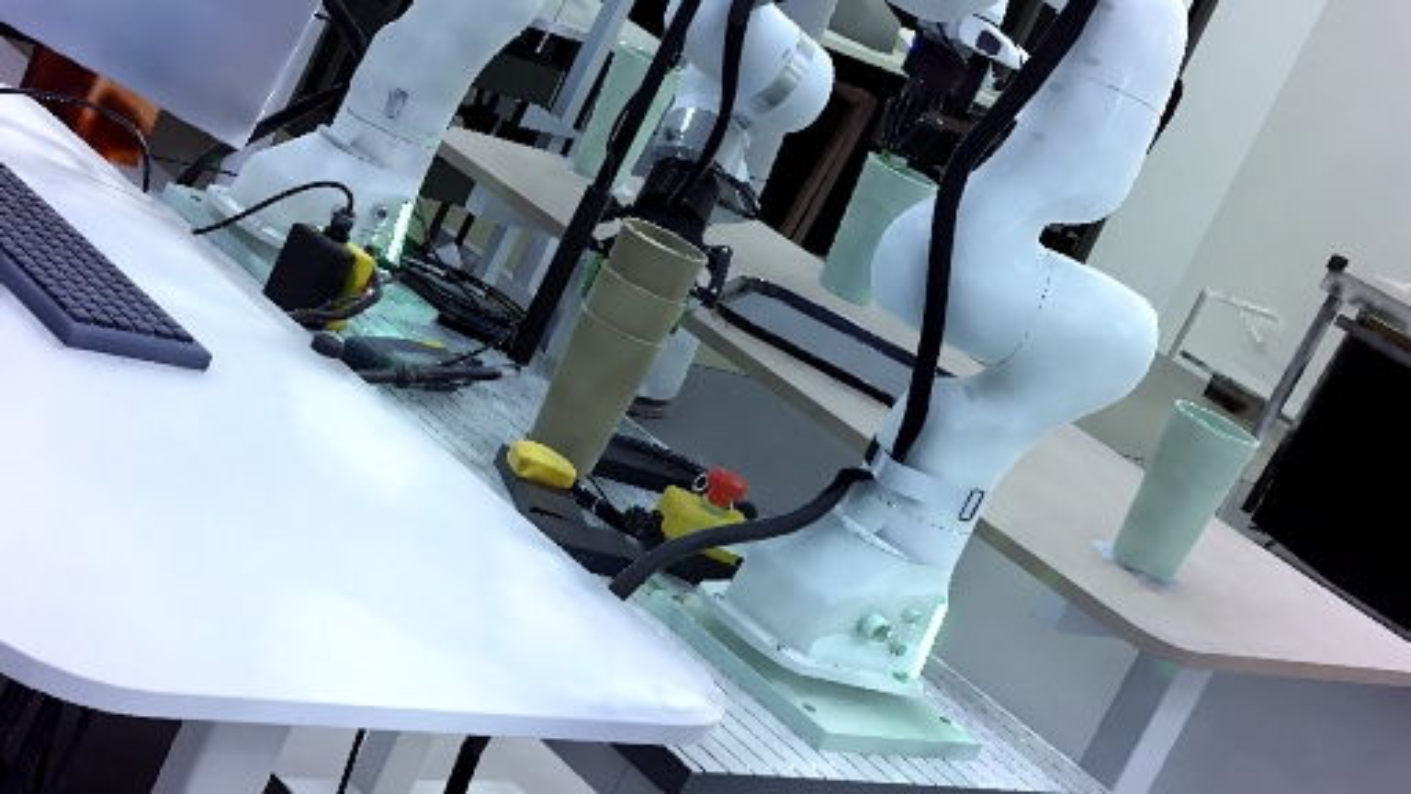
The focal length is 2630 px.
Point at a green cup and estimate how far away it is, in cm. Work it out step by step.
Location: (1202, 436)
Opposite edges: (1142, 572), (1220, 416)
Apparent span = √((1220 − 1142)² + (572 − 416)²) = 174 px
Actual span ≈ 17.5 cm
Distance = focal length × actual span ÷ apparent span = 2630 × 17.5 ÷ 174 = 264.5 cm
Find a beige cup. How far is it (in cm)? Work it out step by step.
Location: (671, 279)
Opposite edges: (614, 239), (697, 281)
Apparent span = √((697 − 614)² + (281 − 239)²) = 93 px
Actual span ≈ 8.6 cm
Distance = focal length × actual span ÷ apparent span = 2630 × 8.6 ÷ 93 = 243.2 cm
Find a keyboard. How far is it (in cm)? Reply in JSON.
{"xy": [84, 312], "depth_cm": 202.6}
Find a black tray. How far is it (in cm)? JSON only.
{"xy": [886, 365], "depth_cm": 292.3}
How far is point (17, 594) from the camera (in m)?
1.553
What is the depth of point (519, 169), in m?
3.049
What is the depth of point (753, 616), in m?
2.207
